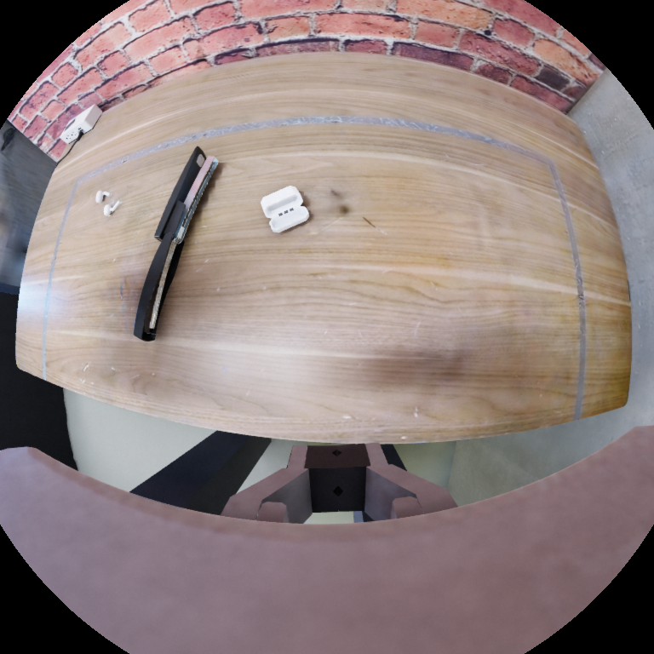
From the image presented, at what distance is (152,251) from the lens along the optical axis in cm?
32.6

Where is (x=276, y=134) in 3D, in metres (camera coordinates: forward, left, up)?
(0.330, 0.079, 0.302)

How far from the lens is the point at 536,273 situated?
30.3cm

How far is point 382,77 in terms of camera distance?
1.091ft

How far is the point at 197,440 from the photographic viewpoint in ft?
3.845

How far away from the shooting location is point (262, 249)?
1.045 ft

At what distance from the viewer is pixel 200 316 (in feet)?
1.040

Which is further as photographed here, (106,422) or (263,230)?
(106,422)

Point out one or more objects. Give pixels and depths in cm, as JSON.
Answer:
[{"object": "white earbud case", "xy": [288, 203], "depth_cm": 31.0}]

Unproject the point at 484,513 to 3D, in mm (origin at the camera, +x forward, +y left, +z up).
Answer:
(30, -26, -31)

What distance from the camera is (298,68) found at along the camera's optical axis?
1.119ft

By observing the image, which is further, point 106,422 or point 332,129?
point 106,422

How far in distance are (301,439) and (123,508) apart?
294 mm

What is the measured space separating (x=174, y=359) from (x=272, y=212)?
235mm

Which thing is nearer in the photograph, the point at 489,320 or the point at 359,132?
the point at 489,320

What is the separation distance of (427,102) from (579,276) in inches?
15.99

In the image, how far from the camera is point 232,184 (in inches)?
12.87

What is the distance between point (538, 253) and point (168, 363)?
0.571m
